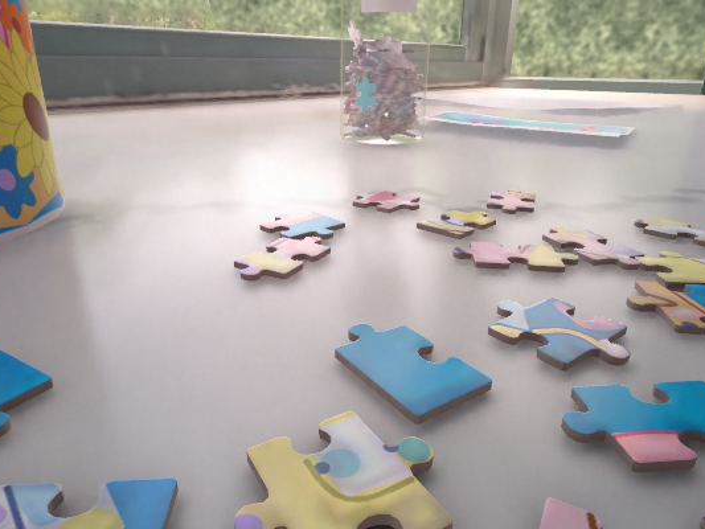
What's the depth to the clear jar at (382,57)? Round it. Reply in plain English.
=> The depth of the clear jar at (382,57) is 28 centimeters.
please estimate depth for point (486,299)
Round it. Reply in plain English.
=> Along the camera's viewing axis, point (486,299) is 10 centimeters out.
Which one is deeper in the image, point (242,441) or point (648,167)? Reply in plain English.
=> Between point (242,441) and point (648,167), the one that lies farther from the camera is point (648,167).
Which is farther from the spot the photo was taken from, point (521,262) or the colourful picture card at (548,126)? Reply in plain English.
=> Comparing how far point (521,262) and the colourful picture card at (548,126) are from the camera, the farther is the colourful picture card at (548,126).
How much distance lies between the colourful picture card at (548,126) and point (290,167), point to point? Round it. Reply in plain English.
=> The vector from the colourful picture card at (548,126) to point (290,167) has a length of 24 centimeters.
What's the distance from my viewpoint to point (349,378)? Round it. Reply in plain English.
=> Relative to the camera, point (349,378) sits at a depth of 8 centimeters.
If you stretched a string from the clear jar at (382,57) straight to point (648,167), how long would it be? Round it. Reply in plain English.
=> From the clear jar at (382,57) to point (648,167) it is 15 centimeters.
For my depth test, please say which of point (585,415) and point (290,167) is the farther object. Reply in plain English.
=> Given point (585,415) and point (290,167), the farther one from the lens is point (290,167).
